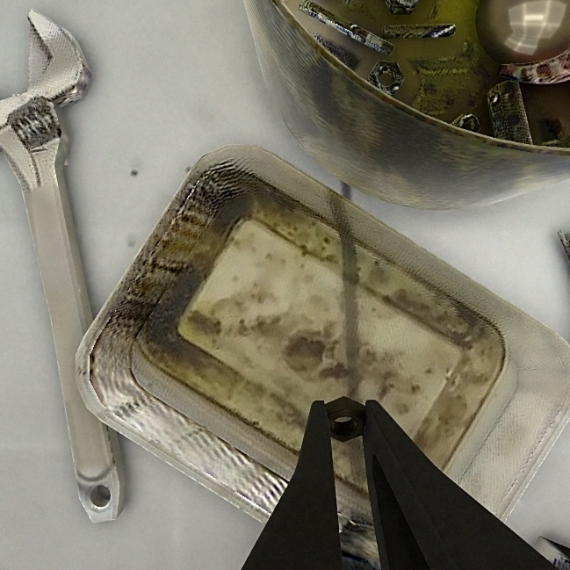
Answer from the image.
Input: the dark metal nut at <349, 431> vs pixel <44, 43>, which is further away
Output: pixel <44, 43>
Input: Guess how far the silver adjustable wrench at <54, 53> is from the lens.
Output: 16.8 cm
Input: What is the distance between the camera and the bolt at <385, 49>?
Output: 15.9 cm
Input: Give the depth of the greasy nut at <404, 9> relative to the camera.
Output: 15.9 cm
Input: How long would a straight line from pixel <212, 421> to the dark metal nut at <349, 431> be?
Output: 7.5 cm
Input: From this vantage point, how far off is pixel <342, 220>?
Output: 15.5 cm
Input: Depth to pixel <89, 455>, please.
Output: 15.8 cm
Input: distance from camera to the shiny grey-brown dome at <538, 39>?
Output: 14.8 cm
